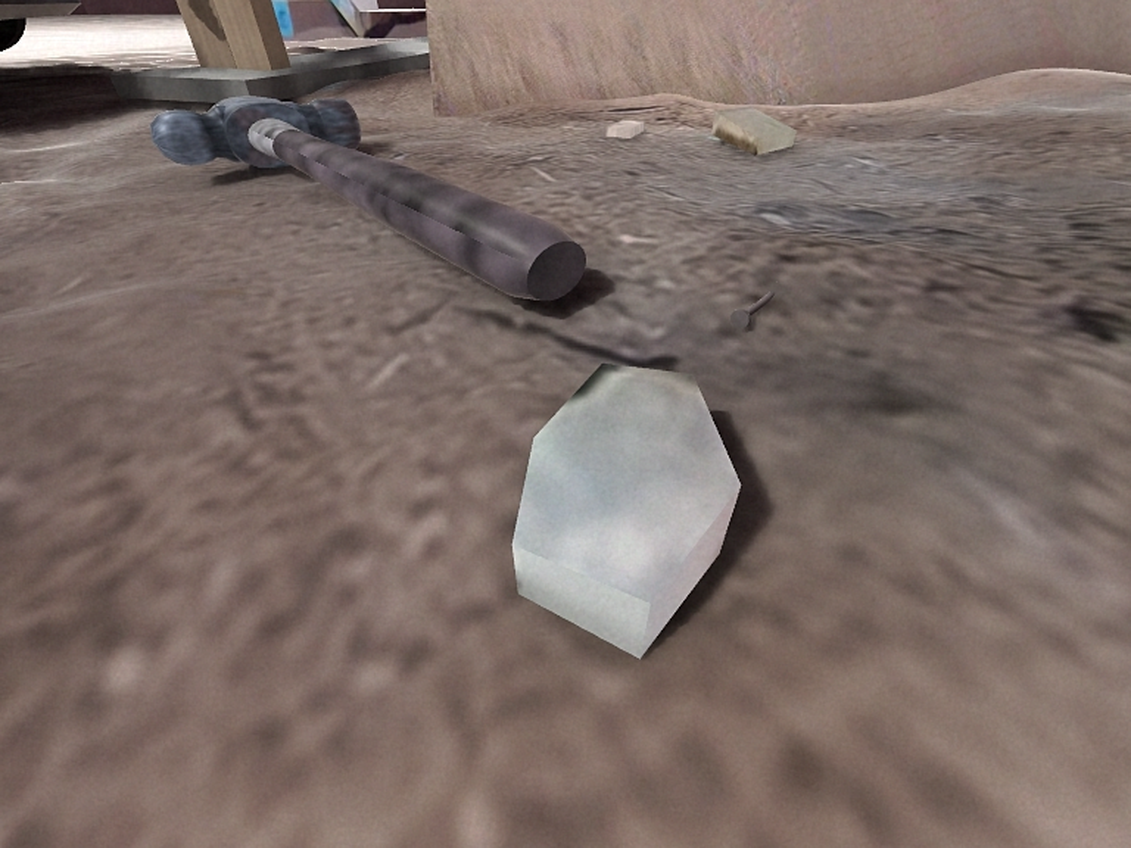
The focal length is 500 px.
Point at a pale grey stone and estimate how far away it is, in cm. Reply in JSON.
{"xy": [623, 480], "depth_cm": 7.4}
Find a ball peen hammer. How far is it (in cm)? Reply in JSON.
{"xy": [379, 184], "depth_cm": 17.1}
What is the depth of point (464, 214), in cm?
14.5
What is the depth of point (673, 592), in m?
0.07
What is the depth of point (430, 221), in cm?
15.1
